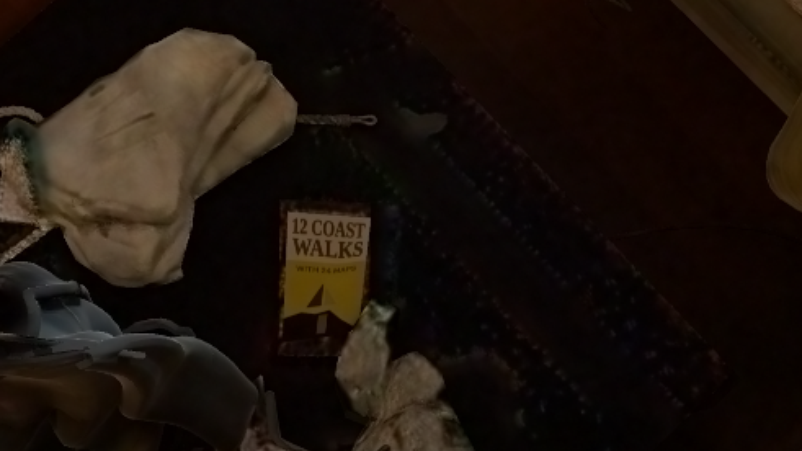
> How much is the width of the yellow book at <320, 260>? [meters]
0.11
> What distance is there between the crumpled white cloth at <191, 123> and the yellow book at <320, 260>? [meters]
0.22
> Give me the range from the camera to the yellow book at <320, 260>. [meters]
2.30
> What's the camera depth reading for the crumpled white cloth at <191, 123>? [meters]
2.31
